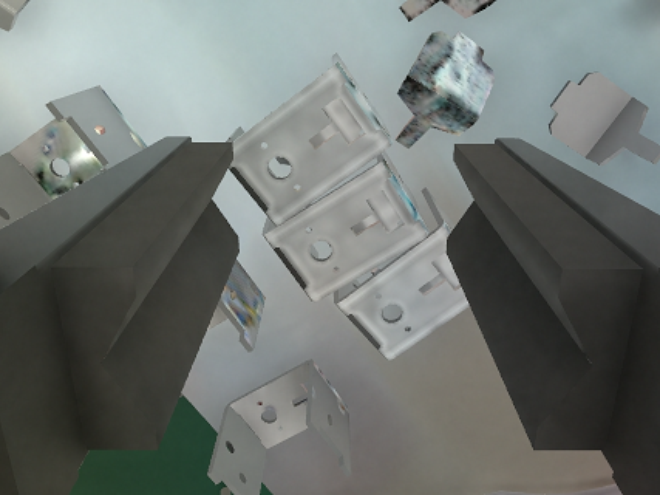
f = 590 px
1. how much behind the spot at (470,290) is the spot at (376,288)
Tell me briefly.
Something like 5 cm.
2. I want to know how far the small grey metal plate near (609,132) is from the camera. Use a full sentence.
The camera is 16 cm from the small grey metal plate near (609,132).
3. The spot at (470,290) is how far from the small grey metal plate near (609,132)? Tell me briefly.
About 9 cm.
4. What's the distance to the spot at (486,84) from the camera position? Tell me briefly.
Somewhere near 15 cm.
5. Please tell me the depth of the spot at (23,396) as seen from the camera. Tell me briefly.
Close to 5 cm.
6. Camera-to-spot at (186,155) range? Tell me briefly.
Roughly 10 cm from the viewpoint.
7. camera to the spot at (244,429) distance pls
Tell me briefly.
It's 19 cm away.
8. Measure how far the spot at (23,396) and the spot at (244,429) are from each other. Tell me briefly.
Close to 15 cm.
